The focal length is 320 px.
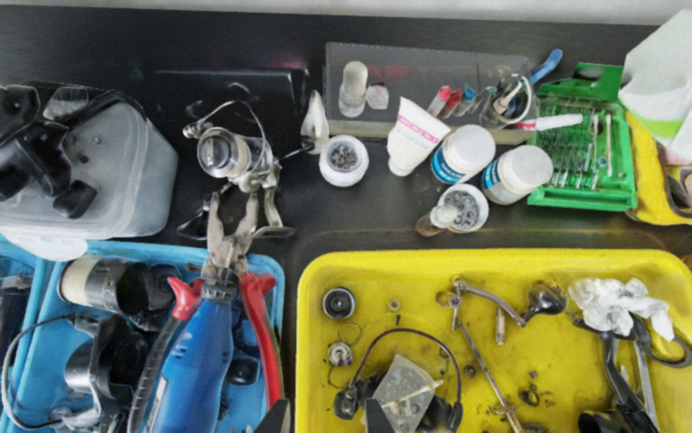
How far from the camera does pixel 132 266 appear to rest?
0.287 m

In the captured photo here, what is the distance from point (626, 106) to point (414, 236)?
221 millimetres

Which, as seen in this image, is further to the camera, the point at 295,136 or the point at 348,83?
the point at 295,136

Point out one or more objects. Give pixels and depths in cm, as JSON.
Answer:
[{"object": "metal cylindrical shaft", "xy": [499, 317], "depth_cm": 31.1}, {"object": "rotor", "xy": [112, 387], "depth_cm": 24.9}, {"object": "crumpled white tissue", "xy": [603, 301], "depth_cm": 30.1}, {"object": "fishing reel spool", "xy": [89, 285], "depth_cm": 24.9}, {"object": "black fishing reel", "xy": [38, 161], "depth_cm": 21.5}]

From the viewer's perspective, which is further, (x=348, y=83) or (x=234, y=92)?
(x=234, y=92)

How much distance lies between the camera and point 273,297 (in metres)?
0.298

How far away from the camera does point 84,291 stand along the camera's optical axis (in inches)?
9.90

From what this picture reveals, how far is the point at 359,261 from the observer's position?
280mm

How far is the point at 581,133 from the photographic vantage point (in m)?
0.362

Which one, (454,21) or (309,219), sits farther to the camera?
(454,21)

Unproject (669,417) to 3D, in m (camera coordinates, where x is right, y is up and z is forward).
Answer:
(0.307, -0.190, 0.302)

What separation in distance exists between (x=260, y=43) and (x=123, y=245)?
0.259 metres

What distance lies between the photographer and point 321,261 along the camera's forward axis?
27.5cm

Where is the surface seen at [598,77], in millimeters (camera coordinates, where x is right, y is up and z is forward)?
(271, 149, 343)

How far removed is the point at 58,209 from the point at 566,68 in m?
0.528

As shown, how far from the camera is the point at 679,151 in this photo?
279 mm

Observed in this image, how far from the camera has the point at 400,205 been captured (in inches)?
13.31

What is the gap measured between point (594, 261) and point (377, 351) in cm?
22.3
